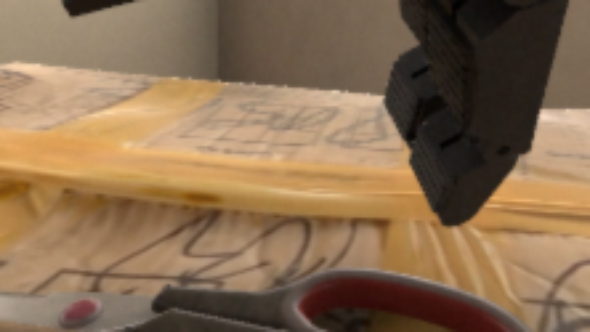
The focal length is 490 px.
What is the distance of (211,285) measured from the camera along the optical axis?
171mm

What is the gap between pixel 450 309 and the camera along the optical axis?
0.445 ft

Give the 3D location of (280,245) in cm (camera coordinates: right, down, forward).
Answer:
(-0.3, 2.7, 18.9)

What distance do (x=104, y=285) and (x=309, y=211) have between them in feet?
0.234

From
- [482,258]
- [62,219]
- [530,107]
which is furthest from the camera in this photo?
[62,219]

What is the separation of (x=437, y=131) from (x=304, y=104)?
7.55 inches

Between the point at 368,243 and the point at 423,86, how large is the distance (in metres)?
0.063

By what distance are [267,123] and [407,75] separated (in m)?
0.151

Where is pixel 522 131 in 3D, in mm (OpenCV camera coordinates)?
(58, -8, 114)

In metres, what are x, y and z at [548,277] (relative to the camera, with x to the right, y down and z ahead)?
(0.085, 0.037, 0.156)

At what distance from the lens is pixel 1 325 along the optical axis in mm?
149

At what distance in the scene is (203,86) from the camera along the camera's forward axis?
14.14 inches

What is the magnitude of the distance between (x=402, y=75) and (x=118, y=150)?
0.157 m

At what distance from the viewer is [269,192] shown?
0.215 meters

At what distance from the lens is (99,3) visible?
12.8cm

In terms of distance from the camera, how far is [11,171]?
23.1 centimetres

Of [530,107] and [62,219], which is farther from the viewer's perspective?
[62,219]

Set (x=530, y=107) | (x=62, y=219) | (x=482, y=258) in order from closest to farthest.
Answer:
(x=530, y=107) < (x=482, y=258) < (x=62, y=219)

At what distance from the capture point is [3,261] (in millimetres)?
190

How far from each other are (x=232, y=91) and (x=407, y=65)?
21.1cm

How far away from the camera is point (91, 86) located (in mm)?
351

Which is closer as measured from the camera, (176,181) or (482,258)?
(482,258)
